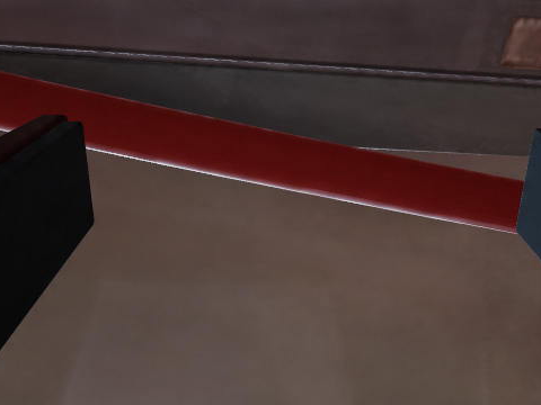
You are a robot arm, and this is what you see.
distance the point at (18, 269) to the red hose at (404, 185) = 15.4 cm
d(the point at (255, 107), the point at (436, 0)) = 8.1 cm
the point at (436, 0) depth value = 21.8 cm
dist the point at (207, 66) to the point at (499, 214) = 12.4 cm
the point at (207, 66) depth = 22.8 cm
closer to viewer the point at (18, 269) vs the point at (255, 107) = the point at (18, 269)
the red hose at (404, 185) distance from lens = 20.6 cm
